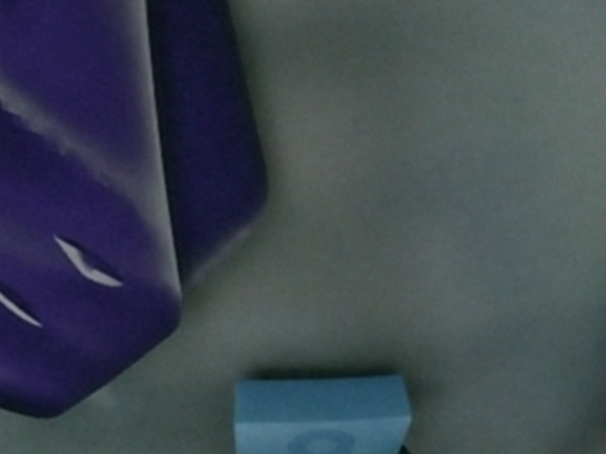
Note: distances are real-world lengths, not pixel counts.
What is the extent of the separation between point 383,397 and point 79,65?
10.0 centimetres

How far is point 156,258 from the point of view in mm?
98

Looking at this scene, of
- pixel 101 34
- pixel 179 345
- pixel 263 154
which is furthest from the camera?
pixel 179 345

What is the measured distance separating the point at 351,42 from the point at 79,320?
83mm

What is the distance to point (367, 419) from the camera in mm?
116

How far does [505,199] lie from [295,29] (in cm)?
5.8

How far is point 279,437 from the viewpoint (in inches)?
4.61

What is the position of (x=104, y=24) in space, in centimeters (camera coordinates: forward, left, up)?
(7.2, 3.2, 3.1)

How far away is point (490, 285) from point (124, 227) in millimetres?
84

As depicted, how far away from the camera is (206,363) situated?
127 millimetres

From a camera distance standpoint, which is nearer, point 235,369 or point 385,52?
point 385,52

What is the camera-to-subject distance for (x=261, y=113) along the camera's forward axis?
0.091 metres

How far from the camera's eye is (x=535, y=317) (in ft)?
0.413

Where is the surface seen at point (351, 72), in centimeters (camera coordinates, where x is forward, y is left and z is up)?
(8.8, -0.9, 2.7)

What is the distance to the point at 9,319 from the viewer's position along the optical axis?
0.353 ft

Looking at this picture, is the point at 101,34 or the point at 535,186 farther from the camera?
the point at 535,186

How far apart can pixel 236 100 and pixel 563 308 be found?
0.334ft

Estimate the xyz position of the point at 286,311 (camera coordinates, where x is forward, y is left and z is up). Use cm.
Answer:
(11.8, 0.4, -2.0)

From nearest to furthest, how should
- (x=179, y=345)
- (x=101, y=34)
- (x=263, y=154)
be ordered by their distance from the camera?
1. (x=101, y=34)
2. (x=263, y=154)
3. (x=179, y=345)

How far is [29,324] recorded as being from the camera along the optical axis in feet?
0.356

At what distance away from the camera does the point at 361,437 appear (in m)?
0.119

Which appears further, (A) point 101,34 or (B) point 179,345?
(B) point 179,345

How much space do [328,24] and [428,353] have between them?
0.087 metres
